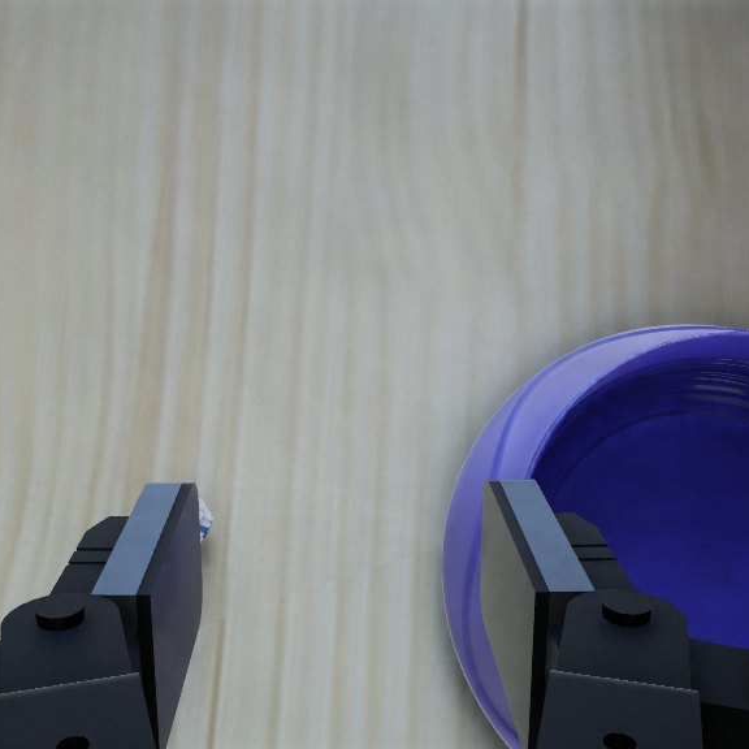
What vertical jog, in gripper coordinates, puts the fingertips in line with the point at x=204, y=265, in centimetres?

Up 2.3 cm

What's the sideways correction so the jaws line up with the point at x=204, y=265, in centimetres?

Left 3.0 cm

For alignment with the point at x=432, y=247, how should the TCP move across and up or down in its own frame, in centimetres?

Right 2.1 cm and up 2.8 cm

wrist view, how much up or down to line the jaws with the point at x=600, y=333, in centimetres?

Up 1.0 cm

